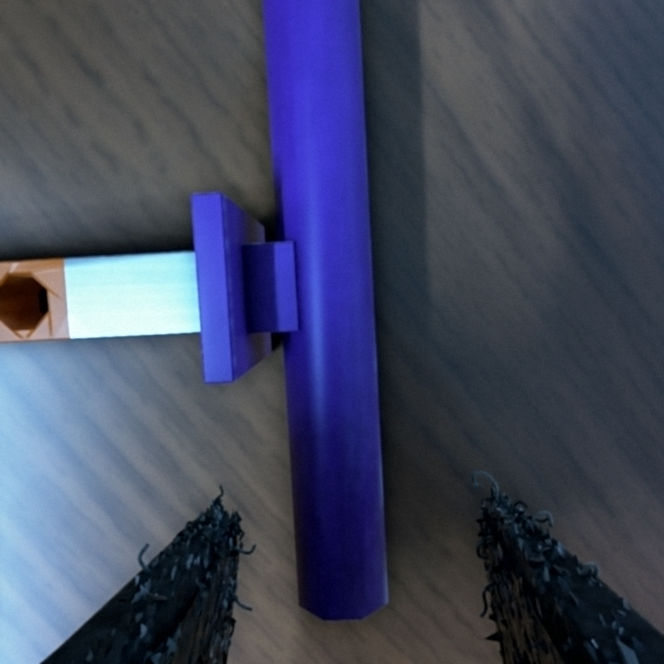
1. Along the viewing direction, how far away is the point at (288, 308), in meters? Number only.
0.080
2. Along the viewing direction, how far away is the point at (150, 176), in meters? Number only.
0.101
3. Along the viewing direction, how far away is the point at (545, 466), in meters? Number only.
0.114
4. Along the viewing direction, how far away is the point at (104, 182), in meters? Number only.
0.100
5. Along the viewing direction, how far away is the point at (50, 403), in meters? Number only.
0.101
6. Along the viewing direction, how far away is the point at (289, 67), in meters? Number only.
0.078
